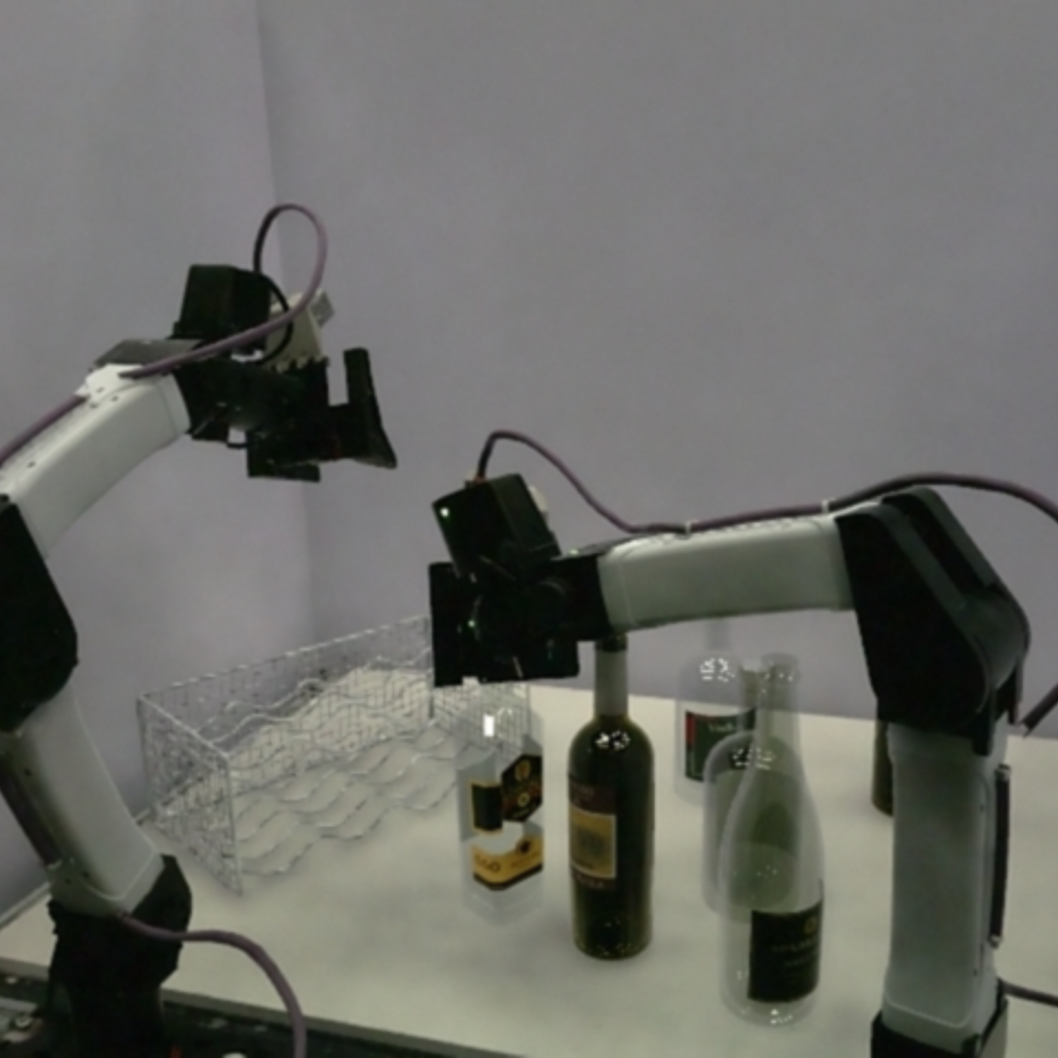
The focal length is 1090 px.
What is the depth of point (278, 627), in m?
1.54
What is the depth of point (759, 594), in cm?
65.0
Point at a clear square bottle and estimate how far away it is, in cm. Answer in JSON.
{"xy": [510, 843], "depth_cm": 98.2}
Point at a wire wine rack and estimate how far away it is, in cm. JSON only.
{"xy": [195, 752], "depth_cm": 105.8}
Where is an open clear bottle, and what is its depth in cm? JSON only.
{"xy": [779, 990], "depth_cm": 85.1}
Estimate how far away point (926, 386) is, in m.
1.33
